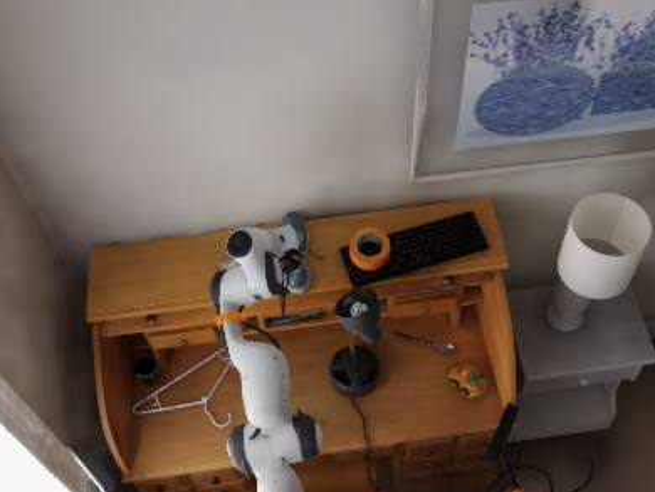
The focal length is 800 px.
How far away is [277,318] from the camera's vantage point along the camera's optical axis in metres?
2.62

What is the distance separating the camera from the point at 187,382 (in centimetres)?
270.0

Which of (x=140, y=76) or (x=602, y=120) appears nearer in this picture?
(x=140, y=76)

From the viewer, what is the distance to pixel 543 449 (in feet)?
10.59

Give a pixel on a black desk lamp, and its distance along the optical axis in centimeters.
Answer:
(361, 316), 219.1 centimeters

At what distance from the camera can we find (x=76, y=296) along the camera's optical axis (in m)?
2.65

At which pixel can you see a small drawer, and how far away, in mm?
(447, 299), 2542 mm

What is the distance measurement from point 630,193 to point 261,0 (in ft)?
4.69

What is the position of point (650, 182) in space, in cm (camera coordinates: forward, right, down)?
(255.4, 104.4, -20.6)

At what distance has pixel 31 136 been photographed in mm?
2105

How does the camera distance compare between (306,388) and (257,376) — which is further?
(306,388)

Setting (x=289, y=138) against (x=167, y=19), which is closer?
(x=167, y=19)

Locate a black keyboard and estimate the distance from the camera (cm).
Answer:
(467, 242), 240.0 cm

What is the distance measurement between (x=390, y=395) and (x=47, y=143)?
1298 mm

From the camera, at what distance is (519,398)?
3.24 m

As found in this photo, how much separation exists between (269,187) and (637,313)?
1.40 m

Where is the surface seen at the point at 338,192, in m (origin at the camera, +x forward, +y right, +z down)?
(2.426, 0.033, -0.162)

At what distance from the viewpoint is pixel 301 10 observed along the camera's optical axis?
1.86m

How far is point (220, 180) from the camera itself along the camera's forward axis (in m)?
2.33

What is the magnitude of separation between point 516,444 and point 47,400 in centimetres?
186.2
